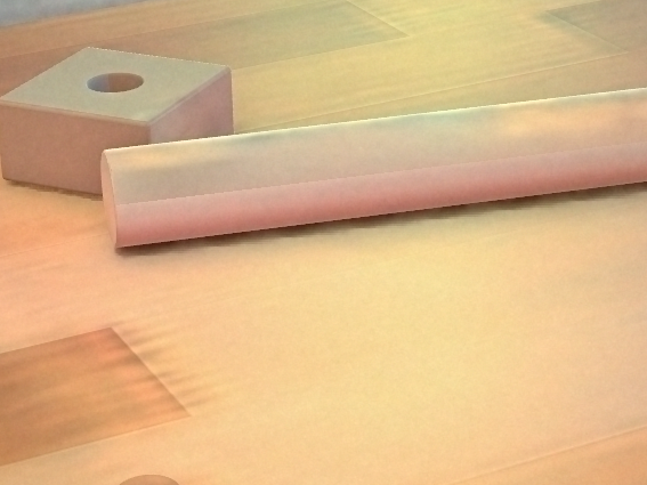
Distance, pixel (121, 394) to pixel (107, 427) in meters? Just the number.
=> 0.009
Distance, pixel (495, 140) to pixel (248, 323) in meters? Just the number.
=> 0.054
Distance, pixel (504, 1) to pixel (115, 389) in meters? Just the number.
=> 0.178
Give me the range from the camera to pixel (121, 394). (in meters) Just the number.
=> 0.260
What's the depth of pixel (115, 389) in this frame in meters? Just the number.
=> 0.261
Is pixel (451, 2) further away from the camera than pixel (107, 427)?
=> yep
Determine whether pixel (504, 1) is positioned farther from the camera than pixel (248, 323).
=> yep
